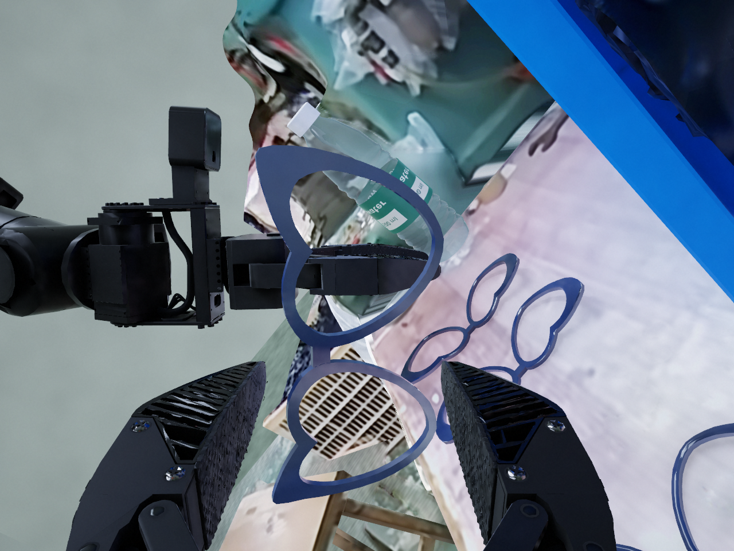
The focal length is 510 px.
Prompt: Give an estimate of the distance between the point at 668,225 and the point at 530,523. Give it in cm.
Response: 14.0 centimetres

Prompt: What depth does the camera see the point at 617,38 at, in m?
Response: 0.340 metres

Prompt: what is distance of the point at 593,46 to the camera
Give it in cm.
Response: 16.7 centimetres

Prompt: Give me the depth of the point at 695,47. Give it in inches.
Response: 5.9 inches

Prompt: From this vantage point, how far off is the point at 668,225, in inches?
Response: 7.8 inches

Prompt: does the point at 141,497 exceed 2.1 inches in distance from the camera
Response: yes

